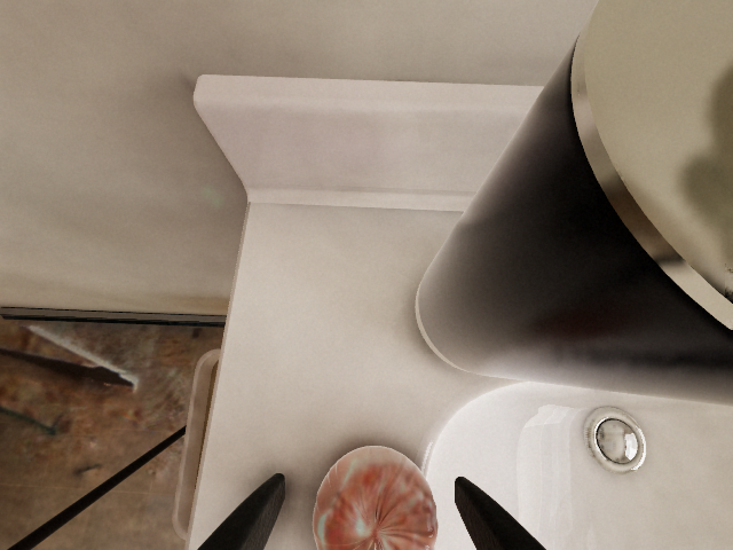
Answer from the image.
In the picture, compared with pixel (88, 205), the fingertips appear lower.
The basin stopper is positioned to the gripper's right.
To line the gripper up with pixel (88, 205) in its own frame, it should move 0.232 meters to the left and 0.150 meters up.
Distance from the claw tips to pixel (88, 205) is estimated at 0.300 meters.
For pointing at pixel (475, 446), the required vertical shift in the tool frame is down.
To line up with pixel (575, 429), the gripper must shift right.
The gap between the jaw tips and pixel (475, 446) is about 0.114 meters.
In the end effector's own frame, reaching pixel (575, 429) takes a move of 0.184 meters to the right, 0.045 meters down and 0.138 meters forward.
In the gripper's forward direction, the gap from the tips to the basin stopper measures 0.127 meters.
